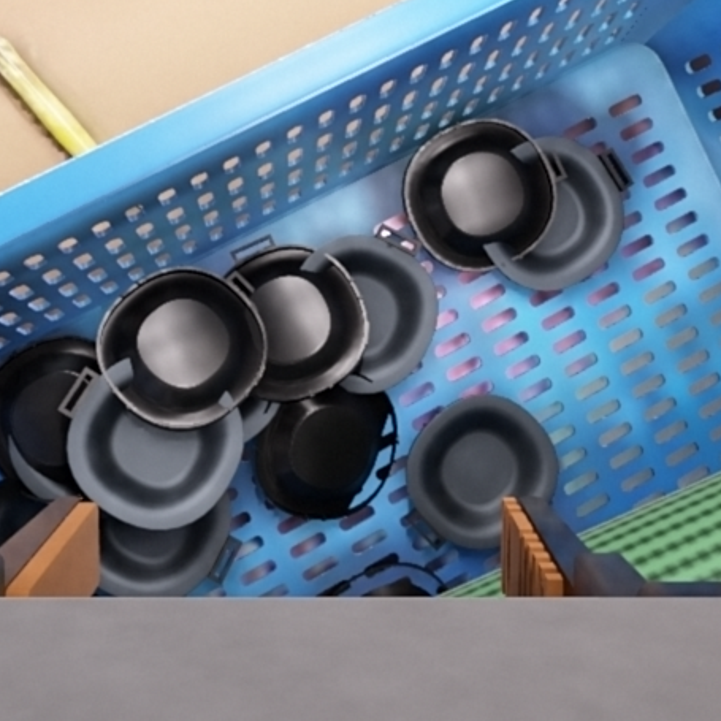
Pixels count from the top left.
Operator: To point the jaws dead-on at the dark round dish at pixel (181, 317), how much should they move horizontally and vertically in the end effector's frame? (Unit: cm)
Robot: Go 5.2 cm left and 1.3 cm up.
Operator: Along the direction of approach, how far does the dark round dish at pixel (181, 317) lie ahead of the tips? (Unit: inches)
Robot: Around 8.2 in forward.
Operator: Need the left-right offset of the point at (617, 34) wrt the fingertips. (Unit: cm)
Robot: I'd say 12.2 cm right.
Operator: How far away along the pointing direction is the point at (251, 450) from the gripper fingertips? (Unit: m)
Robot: Around 0.221 m forward.
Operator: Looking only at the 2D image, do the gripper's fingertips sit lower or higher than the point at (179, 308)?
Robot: The gripper's fingertips are lower in the 2D image.
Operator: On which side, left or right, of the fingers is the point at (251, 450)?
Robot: For the point at (251, 450), it's left.
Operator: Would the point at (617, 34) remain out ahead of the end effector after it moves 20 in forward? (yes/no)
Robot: no
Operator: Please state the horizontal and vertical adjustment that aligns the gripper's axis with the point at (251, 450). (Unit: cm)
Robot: Go 2.7 cm left and 4.1 cm down.
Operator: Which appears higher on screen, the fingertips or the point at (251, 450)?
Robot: In the photo, the point at (251, 450) appears higher than the fingertips.
